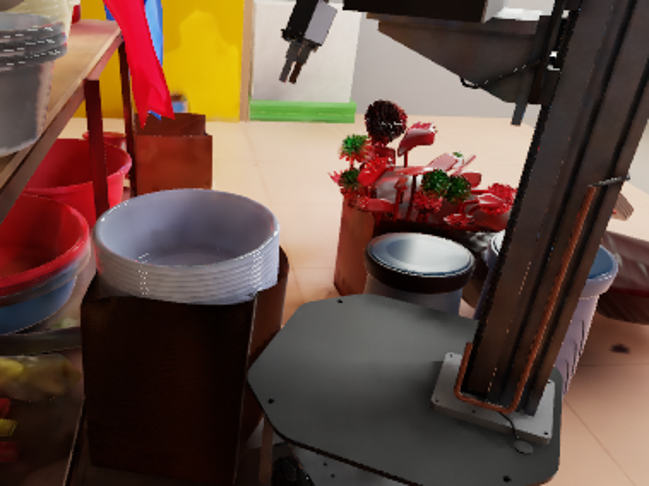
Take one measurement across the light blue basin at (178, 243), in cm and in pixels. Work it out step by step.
Real size ≈ 35.7 cm
Edge pixels: (92, 231), (279, 231)
Size in the image = 279 - 92 = 187 px
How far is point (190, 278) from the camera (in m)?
1.060
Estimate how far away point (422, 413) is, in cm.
102.7
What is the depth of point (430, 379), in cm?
110.9
